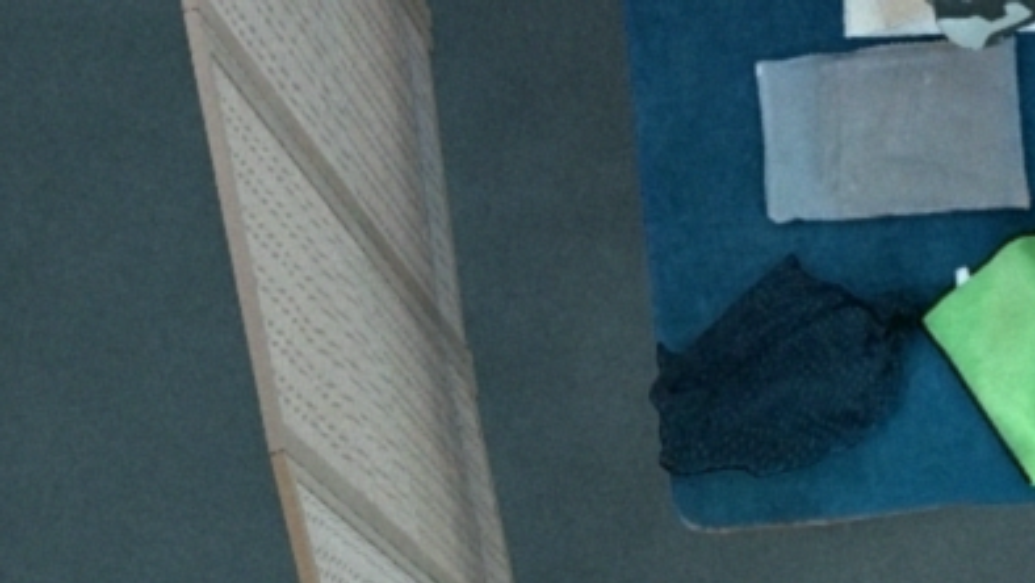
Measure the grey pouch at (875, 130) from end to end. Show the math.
Actual size ≈ 34.7 cm
Opposite edges: (764, 139), (1021, 120)
Apparent size = √((1021 − 764)² + (139 − 120)²) = 258 px
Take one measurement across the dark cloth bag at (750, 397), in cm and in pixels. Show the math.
Actual size ≈ 39.9 cm
Opposite edges: (659, 461), (905, 291)
Apparent size = √((905 − 659)² + (461 − 291)²) = 299 px
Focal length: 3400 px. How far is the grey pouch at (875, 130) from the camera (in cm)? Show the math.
Depth = focal length × actual size / apparent size = 3400 × 34.7 / 258 = 457.3 cm
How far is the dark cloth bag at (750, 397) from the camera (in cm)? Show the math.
Depth = focal length × actual size / apparent size = 3400 × 39.9 / 299 = 453.7 cm
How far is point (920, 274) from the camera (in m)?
4.555
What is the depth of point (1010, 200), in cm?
455.5
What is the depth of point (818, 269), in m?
4.565
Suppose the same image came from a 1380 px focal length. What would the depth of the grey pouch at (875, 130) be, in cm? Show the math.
Depth = focal length × actual size / apparent size = 1380 × 34.7 / 258 = 185.6 cm
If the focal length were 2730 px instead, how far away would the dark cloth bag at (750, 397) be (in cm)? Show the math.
Depth = focal length × actual size / apparent size = 2730 × 39.9 / 299 = 364.3 cm
